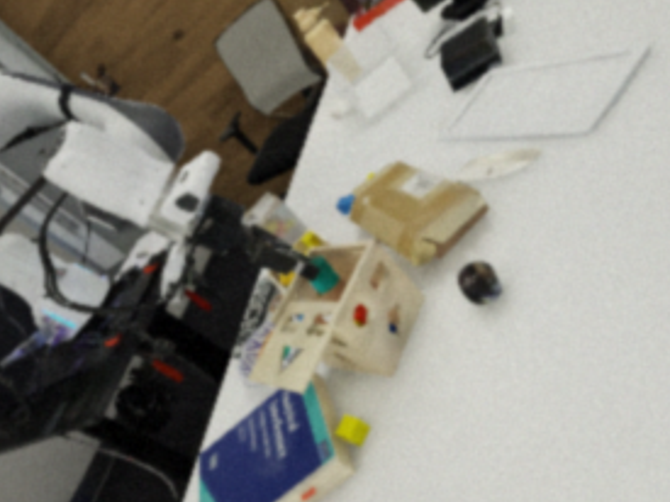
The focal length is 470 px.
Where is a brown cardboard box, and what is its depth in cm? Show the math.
Location: (420, 201)
Opposite edges: (388, 246), (437, 175)
Apparent size = √((437 - 388)² + (246 - 175)²) = 86 px
True size ≈ 15.2 cm
Distance from the camera = focal length × true size / apparent size = 470 × 15.2 / 86 = 83.1 cm
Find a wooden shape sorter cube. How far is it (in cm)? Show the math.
Location: (361, 281)
Opposite edges: (282, 298), (404, 347)
Apparent size = √((404 - 282)² + (347 - 298)²) = 131 px
True size ≈ 19.4 cm
Distance from the camera = focal length × true size / apparent size = 470 × 19.4 / 131 = 69.6 cm
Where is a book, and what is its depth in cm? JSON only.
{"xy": [254, 481], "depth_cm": 65.8}
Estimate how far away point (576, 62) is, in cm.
83.8
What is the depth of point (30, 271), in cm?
101.8
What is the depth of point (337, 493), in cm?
61.5
